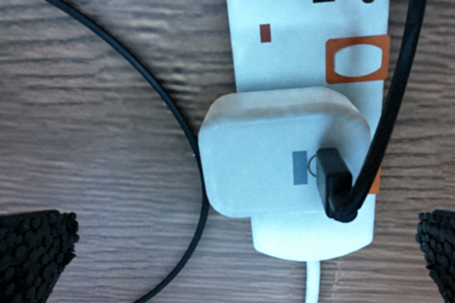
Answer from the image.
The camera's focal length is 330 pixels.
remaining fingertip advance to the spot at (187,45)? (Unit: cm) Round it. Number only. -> 9
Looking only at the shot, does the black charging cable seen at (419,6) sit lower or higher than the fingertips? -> higher
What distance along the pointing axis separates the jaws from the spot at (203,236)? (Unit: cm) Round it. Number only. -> 11
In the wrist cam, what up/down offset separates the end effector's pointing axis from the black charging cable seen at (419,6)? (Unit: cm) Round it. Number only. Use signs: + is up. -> 6
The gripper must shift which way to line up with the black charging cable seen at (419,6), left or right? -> right
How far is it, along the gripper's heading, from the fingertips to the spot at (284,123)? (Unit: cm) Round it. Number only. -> 3
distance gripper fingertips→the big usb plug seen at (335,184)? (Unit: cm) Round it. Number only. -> 3
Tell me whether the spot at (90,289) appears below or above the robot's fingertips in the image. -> below
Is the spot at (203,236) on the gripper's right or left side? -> left
